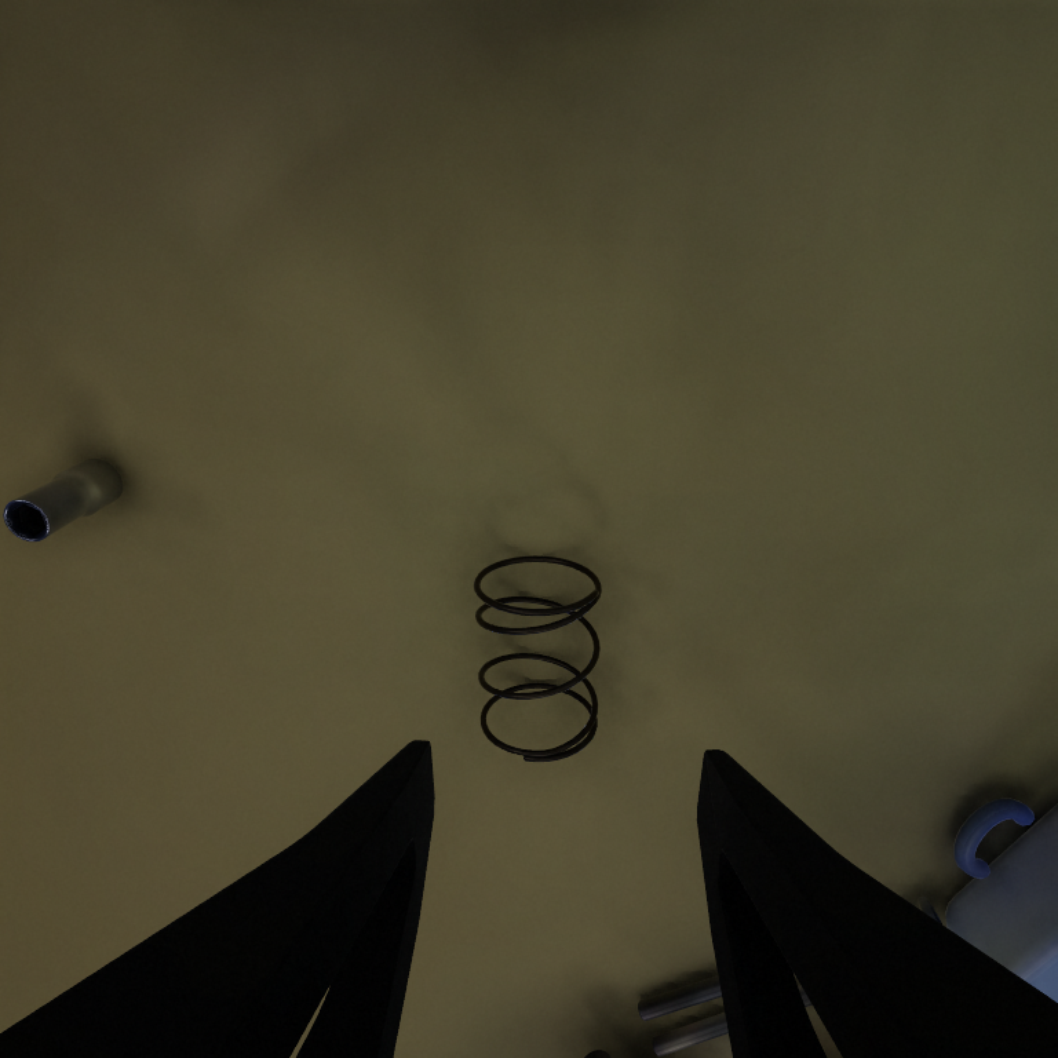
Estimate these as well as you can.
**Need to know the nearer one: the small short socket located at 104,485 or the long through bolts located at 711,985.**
the small short socket

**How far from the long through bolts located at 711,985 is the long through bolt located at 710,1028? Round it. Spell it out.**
two centimetres

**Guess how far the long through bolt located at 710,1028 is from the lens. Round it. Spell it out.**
twenty-three centimetres

